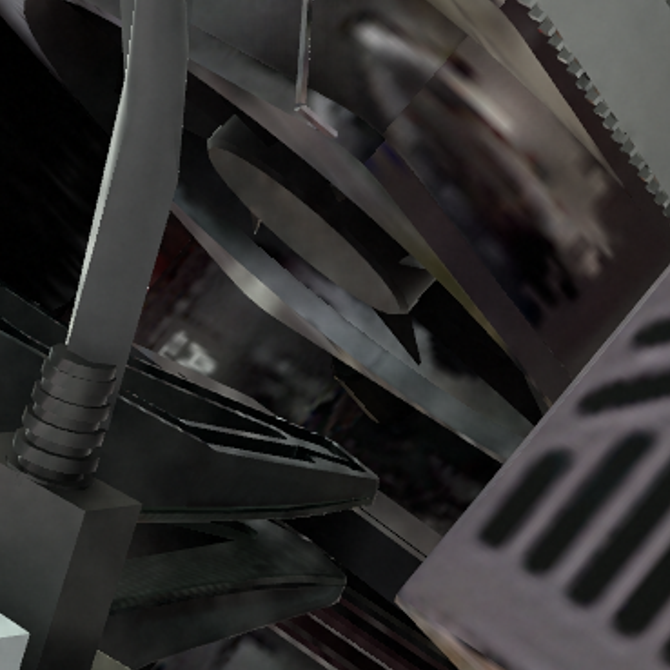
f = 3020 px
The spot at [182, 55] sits 0.26 m from the camera.
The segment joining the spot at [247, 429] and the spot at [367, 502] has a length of 0.02 m.
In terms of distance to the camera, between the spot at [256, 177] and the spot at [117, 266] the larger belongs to the spot at [256, 177].
